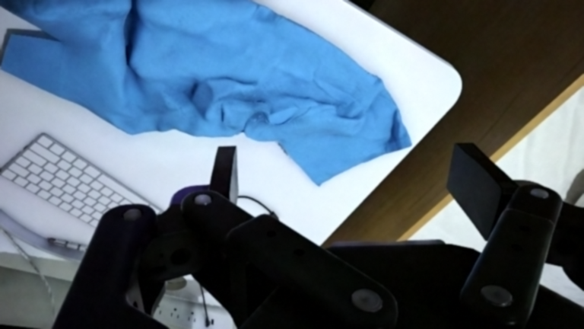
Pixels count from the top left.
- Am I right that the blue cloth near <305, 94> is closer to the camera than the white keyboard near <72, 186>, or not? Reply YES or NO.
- YES.
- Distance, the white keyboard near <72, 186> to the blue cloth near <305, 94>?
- 16.0 inches.
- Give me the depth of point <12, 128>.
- 22.7 inches.
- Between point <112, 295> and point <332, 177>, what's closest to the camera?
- Point <112, 295>.
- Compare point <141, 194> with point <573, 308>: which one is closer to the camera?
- Point <573, 308>.
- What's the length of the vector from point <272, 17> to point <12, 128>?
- 16.1 inches.
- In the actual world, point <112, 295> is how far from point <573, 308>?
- 3.7 inches.
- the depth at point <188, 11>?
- 17.3 inches.
